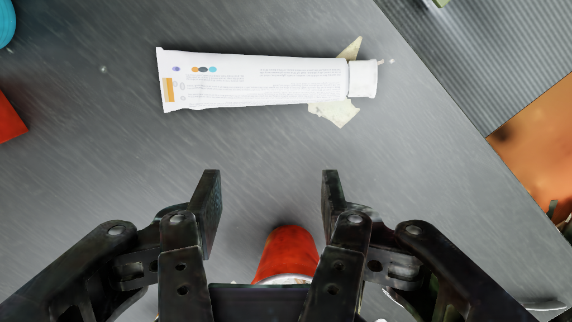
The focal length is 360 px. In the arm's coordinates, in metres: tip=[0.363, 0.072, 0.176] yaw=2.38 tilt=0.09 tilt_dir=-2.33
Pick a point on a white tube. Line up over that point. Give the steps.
White tube: at (242, 74)
Where the gripper would land: (278, 113)
Offset right in the picture ≈ -0.027 m
Offset up in the picture ≈ 0.037 m
Picture right, in the arm's axes = (cos(yaw), sin(yaw)) = (cos(2.38), sin(2.38)) = (-0.724, 0.690)
Picture up, in the arm's axes = (-sin(yaw), cos(yaw)) = (-0.690, -0.724)
Move = offset right × picture right + offset up × picture up = -0.027 × (-0.724, 0.690) + 0.037 × (-0.690, -0.724) = (-0.006, -0.045) m
Goal = tip + move = (0.363, 0.072) + (-0.006, -0.045) = (0.357, 0.027) m
Length of the move = √((-0.006)² + (-0.045)²) = 0.045 m
Lined up before the move (within 0.02 m)? 0.045 ≥ 0.02, so no
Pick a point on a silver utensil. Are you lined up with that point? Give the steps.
Silver utensil: at (552, 306)
Where the gripper would land: (278, 113)
Offset right in the picture ≈ 0.280 m
Offset up in the picture ≈ -0.200 m
Picture right, in the arm's axes = (cos(yaw), sin(yaw)) = (cos(2.38), sin(2.38)) = (-0.724, 0.690)
Picture up, in the arm's axes = (-sin(yaw), cos(yaw)) = (-0.690, -0.724)
Move = offset right × picture right + offset up × picture up = 0.280 × (-0.724, 0.690) + (-0.200) × (-0.690, -0.724) = (-0.065, 0.338) m
Goal = tip + move = (0.363, 0.072) + (-0.065, 0.338) = (0.298, 0.410) m
Length of the move = √((-0.065)² + 0.338²) = 0.344 m
Lined up (within 0.02 m)? 0.344 ≥ 0.02, so no
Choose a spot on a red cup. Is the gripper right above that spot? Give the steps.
Red cup: at (291, 247)
Where the gripper would land: (278, 113)
Offset right in the picture ≈ 0.010 m
Offset up in the picture ≈ -0.104 m
Picture right, in the arm's axes = (cos(yaw), sin(yaw)) = (cos(2.38), sin(2.38)) = (-0.724, 0.690)
Picture up, in the arm's axes = (-sin(yaw), cos(yaw)) = (-0.690, -0.724)
Move = offset right × picture right + offset up × picture up = 0.010 × (-0.724, 0.690) + (-0.104) × (-0.690, -0.724) = (0.065, 0.082) m
Goal = tip + move = (0.363, 0.072) + (0.065, 0.082) = (0.428, 0.154) m
Length of the move = √(0.065² + 0.082²) = 0.105 m
Lined up (within 0.02 m)? 0.105 ≥ 0.02, so no
